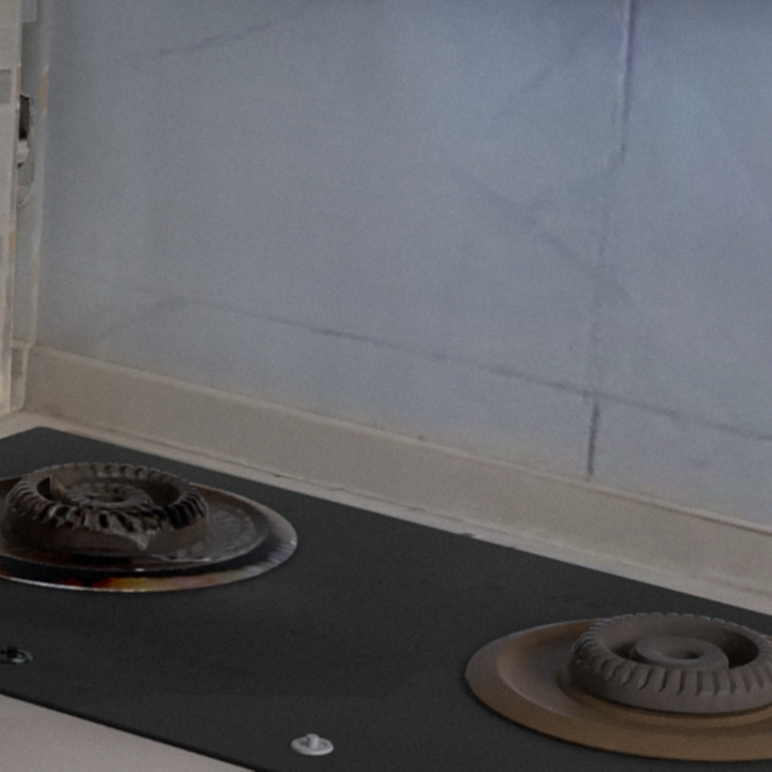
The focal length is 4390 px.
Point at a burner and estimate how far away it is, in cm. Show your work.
Pixel: (127, 499)
Endpoints: (5, 507), (207, 507)
Apparent size = 207 - 5 = 202 px
Physical size ~ 11.9 cm
Distance from the camera = focal length * physical size / apparent size = 4390 * 11.9 / 202 = 258.6 cm
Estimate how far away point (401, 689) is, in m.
2.374
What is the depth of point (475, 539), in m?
2.638
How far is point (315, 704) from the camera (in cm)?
234.3
